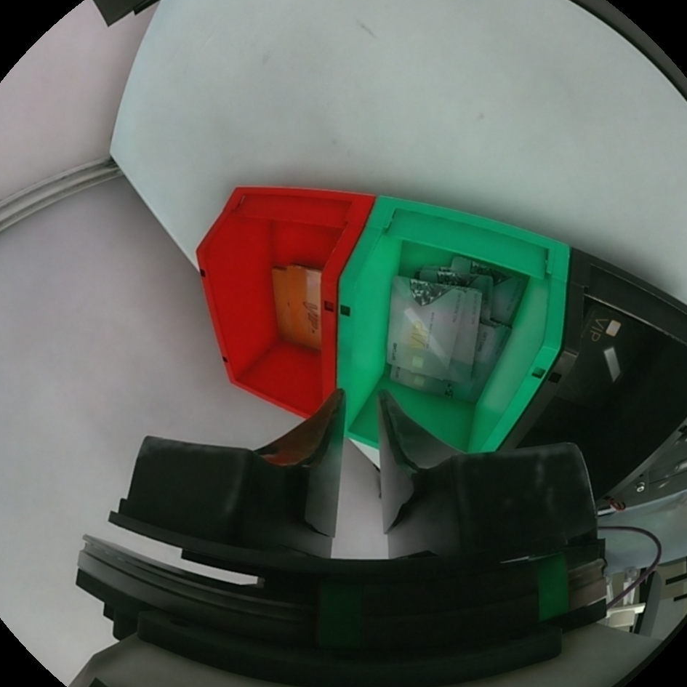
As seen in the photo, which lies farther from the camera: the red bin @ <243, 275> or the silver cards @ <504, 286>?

red bin

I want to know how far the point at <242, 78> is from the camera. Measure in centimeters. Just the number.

17.7

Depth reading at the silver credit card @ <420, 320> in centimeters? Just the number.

22.3

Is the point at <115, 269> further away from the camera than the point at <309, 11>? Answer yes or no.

Yes

